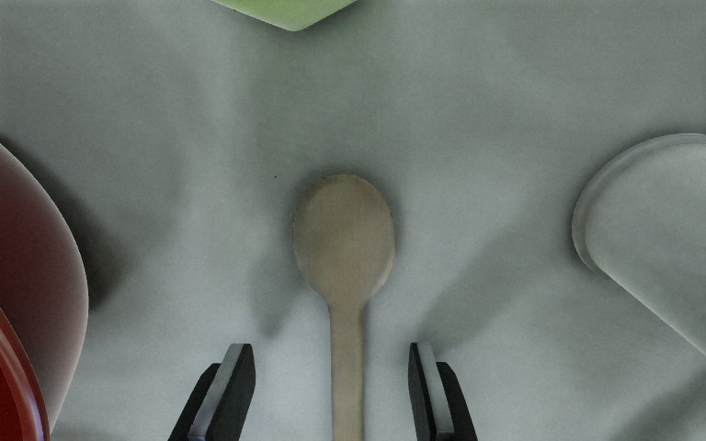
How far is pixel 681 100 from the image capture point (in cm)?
9.3

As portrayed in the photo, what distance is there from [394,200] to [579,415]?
115 mm

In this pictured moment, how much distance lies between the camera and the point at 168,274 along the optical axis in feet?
0.432

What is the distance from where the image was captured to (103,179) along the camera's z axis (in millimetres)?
119

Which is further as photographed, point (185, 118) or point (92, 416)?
point (92, 416)

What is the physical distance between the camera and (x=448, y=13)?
0.090 m

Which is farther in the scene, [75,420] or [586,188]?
[75,420]

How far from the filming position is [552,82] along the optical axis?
0.309 feet

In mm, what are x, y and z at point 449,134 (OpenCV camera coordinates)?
(27, -25, 102)

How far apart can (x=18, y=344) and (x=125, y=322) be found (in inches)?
2.90

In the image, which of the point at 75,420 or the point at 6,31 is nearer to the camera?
the point at 6,31

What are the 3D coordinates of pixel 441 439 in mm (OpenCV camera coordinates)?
(23, 58, 94)

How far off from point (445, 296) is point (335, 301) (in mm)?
38

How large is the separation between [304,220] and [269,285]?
0.032m

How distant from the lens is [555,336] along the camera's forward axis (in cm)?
12.5

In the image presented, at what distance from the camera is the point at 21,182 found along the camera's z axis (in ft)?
0.322

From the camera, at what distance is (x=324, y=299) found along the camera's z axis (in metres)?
0.122
